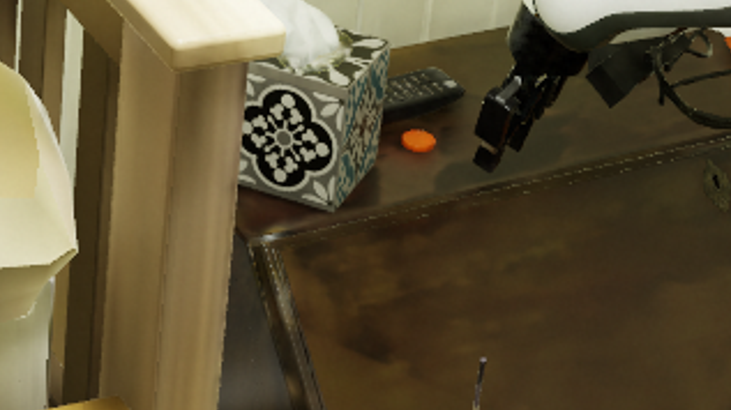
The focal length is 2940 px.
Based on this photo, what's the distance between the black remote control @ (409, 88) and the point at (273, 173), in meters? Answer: approx. 0.22 meters
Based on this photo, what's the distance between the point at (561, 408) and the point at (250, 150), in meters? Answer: approx. 0.38 meters
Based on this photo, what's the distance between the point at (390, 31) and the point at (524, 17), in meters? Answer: approx. 0.41 meters
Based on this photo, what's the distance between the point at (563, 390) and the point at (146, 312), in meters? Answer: approx. 1.26 meters
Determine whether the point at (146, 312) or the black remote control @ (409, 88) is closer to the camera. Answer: the point at (146, 312)
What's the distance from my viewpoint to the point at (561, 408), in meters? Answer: approx. 2.75 meters
